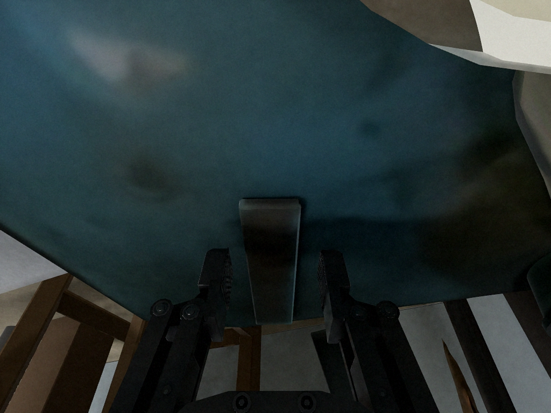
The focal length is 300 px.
Of the dark flat bar at pixel (269, 249) and the surface at (34, 303), which one is farther from the camera? Answer: The surface at (34, 303)
how far is the dark flat bar at pixel (269, 249) from the surface at (460, 134) in real life
A rough figure will do. Say it as you would aloud. Answer: Nine centimetres
Who's farther from the camera here, the surface at (67, 279) or the surface at (65, 235)? Answer: The surface at (67, 279)
Guess how far the surface at (190, 360) is from the lens. A rough figure will do. Say it as you would aloud. Answer: Nine centimetres
Tell me how far into the scene the surface at (49, 211) sits, measured from the camera. A rough figure will do. Say it as you would aloud. Answer: Thirteen centimetres
farther from camera: the surface at (460, 134) or the surface at (31, 313)? Answer: The surface at (31, 313)
If you stretched a string from the surface at (67, 279) straight to the surface at (49, 211), how long would it be? A rough figure will do. Say it as you would aloud. Answer: Fifty-seven centimetres
